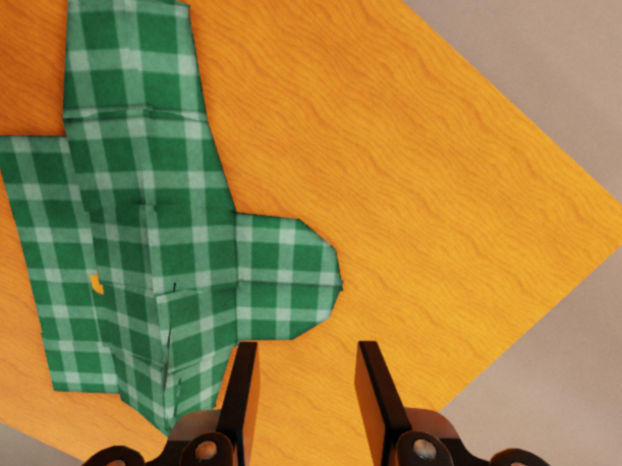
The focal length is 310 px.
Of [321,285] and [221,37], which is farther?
[321,285]

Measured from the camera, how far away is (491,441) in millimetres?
480

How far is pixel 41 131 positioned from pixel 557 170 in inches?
17.65

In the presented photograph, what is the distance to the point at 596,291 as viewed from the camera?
41.9 centimetres

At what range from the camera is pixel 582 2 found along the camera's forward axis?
0.33m

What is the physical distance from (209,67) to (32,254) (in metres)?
0.24

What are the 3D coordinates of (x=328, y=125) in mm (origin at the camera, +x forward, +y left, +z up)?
(267, -14, 90)

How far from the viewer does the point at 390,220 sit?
29.0 centimetres

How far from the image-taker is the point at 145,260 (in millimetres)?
256

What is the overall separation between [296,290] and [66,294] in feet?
0.73

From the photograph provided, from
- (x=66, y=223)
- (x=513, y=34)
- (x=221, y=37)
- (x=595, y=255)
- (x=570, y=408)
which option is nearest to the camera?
(x=221, y=37)

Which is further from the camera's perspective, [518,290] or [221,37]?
[518,290]

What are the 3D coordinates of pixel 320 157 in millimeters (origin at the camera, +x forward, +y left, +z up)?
(273, -7, 65)

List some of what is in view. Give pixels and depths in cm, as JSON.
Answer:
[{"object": "green plaid garment", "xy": [120, 279], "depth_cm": 26.8}]

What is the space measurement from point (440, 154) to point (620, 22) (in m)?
0.26

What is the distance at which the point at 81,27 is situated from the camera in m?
0.23

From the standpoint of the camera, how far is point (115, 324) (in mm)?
284

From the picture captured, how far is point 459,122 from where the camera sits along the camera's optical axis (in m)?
0.27
